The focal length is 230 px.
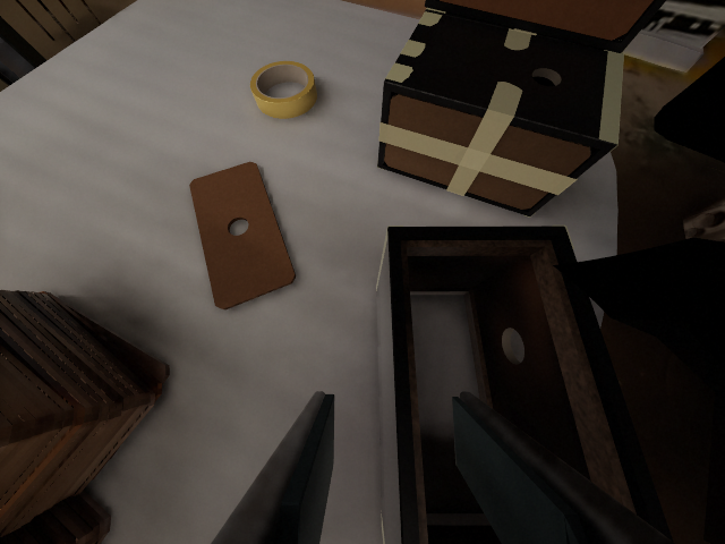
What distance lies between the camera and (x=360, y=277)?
10.55 inches

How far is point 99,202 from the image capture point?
0.305 meters

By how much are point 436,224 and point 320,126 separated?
236 mm

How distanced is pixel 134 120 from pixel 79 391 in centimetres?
40.0

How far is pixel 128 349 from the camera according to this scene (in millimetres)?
236

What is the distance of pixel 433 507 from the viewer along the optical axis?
19.7 centimetres

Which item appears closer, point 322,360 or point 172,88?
point 322,360

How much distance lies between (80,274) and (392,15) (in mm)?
670

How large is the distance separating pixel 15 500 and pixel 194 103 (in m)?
0.477

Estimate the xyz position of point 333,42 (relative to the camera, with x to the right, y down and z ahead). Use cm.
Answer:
(-5.3, -42.5, 42.2)

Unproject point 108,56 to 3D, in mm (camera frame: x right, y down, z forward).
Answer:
(-459, -390, 412)

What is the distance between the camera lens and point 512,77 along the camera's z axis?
22.1 centimetres

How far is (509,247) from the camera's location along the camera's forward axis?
0.141 metres

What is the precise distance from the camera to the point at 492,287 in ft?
0.675

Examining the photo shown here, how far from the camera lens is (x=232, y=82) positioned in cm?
38.6

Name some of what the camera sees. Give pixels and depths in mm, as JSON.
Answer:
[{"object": "yellow tape roll", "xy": [291, 74], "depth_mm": 373}, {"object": "brown panel", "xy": [248, 277], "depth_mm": 262}, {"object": "taped black box", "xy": [525, 102], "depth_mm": 209}]

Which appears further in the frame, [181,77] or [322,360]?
[181,77]

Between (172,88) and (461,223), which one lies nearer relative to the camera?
(461,223)
